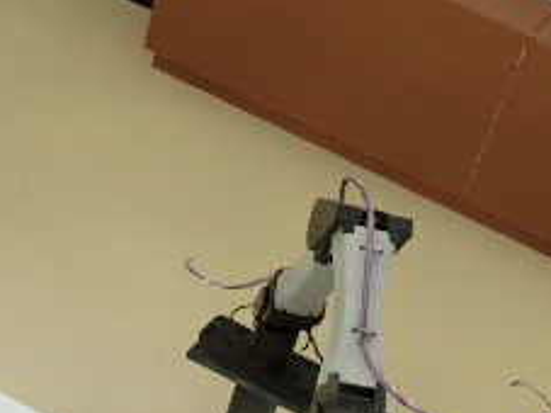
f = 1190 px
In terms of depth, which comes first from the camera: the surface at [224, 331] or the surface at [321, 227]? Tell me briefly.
The surface at [321, 227], I think.
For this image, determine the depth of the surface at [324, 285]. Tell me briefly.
It's 1.49 m away.
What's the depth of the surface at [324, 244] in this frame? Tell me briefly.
Its depth is about 1.36 m.
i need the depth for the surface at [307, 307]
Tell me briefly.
Roughly 1.56 m.
